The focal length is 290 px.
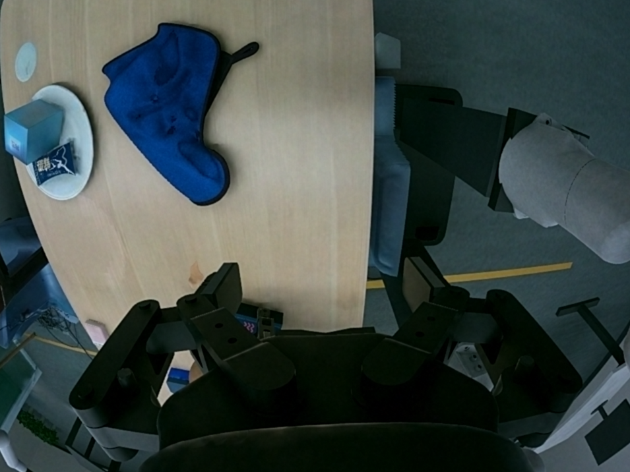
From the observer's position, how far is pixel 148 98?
31.7cm

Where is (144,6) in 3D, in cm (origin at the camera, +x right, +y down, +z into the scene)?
(-24.0, -32.5, 27.1)

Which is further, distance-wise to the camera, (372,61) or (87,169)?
(87,169)

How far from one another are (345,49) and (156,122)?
268 millimetres

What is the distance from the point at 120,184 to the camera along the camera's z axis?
39.8 centimetres

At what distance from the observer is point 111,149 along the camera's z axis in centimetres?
37.0

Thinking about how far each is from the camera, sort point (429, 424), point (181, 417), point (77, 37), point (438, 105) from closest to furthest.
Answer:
point (429, 424), point (181, 417), point (77, 37), point (438, 105)

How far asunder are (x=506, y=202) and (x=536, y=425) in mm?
452

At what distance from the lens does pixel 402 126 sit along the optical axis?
84.9 cm

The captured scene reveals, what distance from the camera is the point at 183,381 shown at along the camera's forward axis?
0.593 meters

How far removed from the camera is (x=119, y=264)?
1.549 ft

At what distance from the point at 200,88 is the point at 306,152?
169 millimetres

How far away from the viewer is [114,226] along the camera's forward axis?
43.4 cm

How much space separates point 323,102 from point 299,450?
389 millimetres

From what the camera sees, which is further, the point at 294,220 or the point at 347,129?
the point at 294,220

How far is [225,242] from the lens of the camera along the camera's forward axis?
45.4 cm

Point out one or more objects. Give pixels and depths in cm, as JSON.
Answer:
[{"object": "light blue box", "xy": [28, 124], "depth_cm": 26.2}, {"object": "pale blue round disc", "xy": [27, 76], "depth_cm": 28.2}, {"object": "dark blue snack packet", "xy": [55, 163], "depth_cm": 34.6}]

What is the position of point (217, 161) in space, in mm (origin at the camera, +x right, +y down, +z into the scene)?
(-131, -100, 367)
